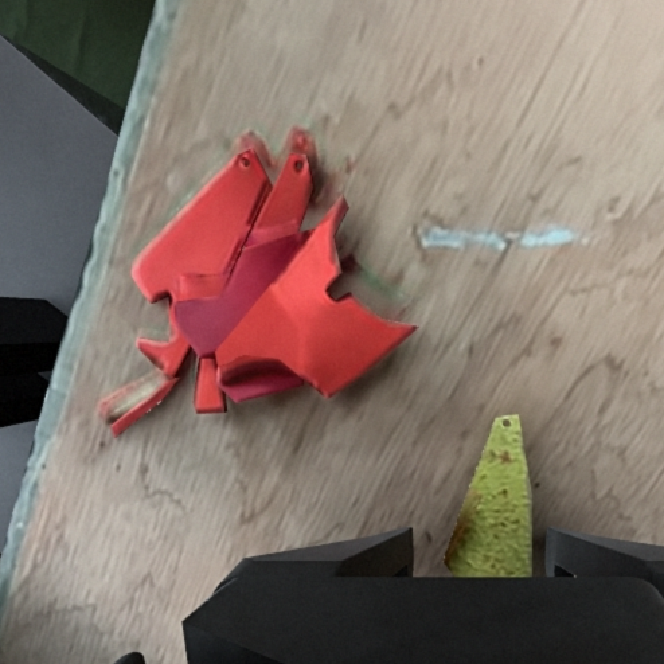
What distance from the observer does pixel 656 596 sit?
51mm

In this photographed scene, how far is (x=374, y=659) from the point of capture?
5.4cm

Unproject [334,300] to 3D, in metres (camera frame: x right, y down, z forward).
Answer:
(0.005, -0.007, 0.145)

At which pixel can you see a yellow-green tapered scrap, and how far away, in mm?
(498, 499), 129 mm

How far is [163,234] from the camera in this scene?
0.535 feet

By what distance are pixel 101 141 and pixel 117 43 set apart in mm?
357

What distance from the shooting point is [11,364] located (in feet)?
2.183

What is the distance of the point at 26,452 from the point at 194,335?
76.4cm

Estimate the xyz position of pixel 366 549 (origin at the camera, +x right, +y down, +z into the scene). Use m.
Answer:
(0.008, 0.043, 0.087)

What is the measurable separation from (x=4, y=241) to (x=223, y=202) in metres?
0.727

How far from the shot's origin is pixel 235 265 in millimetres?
153

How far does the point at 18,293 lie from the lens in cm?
78.7

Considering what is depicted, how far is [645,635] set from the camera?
0.043 m

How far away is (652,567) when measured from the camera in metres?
0.056
